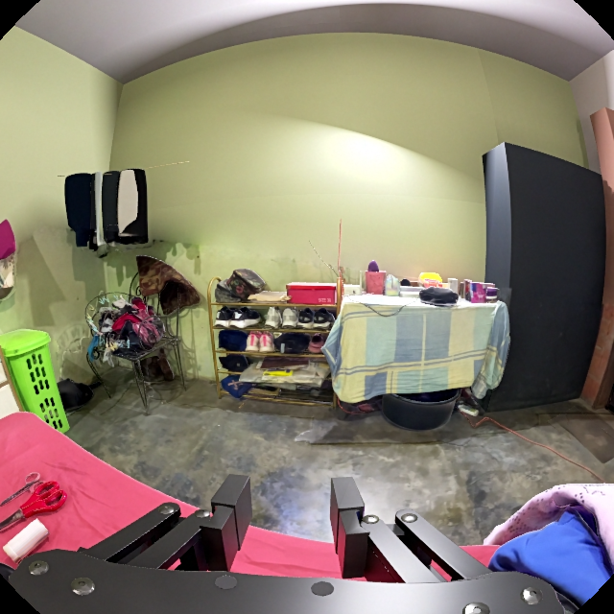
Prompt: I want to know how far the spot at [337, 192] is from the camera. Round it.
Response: 1.8 m.

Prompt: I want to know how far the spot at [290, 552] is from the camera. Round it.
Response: 0.2 m.

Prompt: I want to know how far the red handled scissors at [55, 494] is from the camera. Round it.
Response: 0.2 m.

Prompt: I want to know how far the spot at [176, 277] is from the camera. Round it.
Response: 1.8 m.

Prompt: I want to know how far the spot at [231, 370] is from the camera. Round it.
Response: 1.9 m.

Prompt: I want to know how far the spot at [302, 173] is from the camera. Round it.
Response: 1.8 m.

